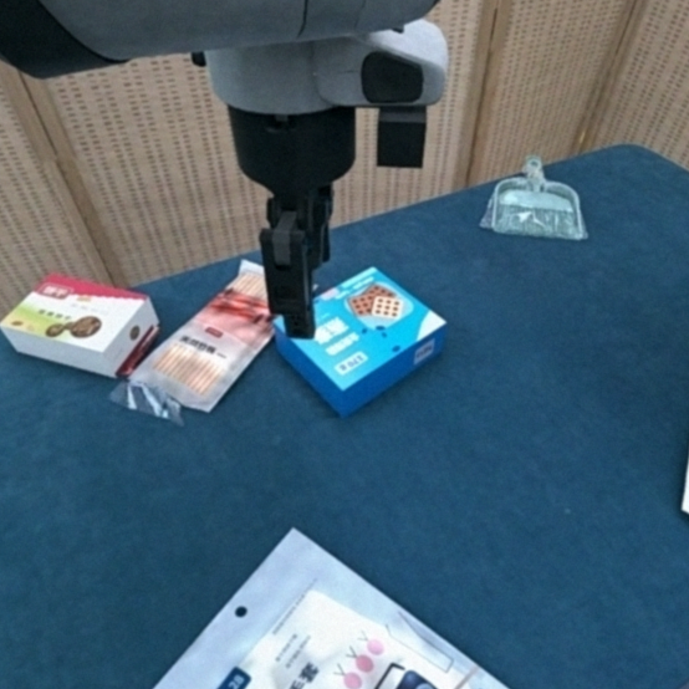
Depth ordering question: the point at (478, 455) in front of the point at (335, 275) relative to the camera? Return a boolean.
true
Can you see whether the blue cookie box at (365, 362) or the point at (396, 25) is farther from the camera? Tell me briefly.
the blue cookie box at (365, 362)
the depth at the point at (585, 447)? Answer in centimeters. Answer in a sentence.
I'd estimate 57.1 centimetres.
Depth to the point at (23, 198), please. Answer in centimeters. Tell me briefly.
116.3 centimetres, roughly.
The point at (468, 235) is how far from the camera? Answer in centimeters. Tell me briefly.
Estimated at 83.3 centimetres.
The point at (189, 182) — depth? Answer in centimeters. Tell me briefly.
124.4 centimetres from the camera.
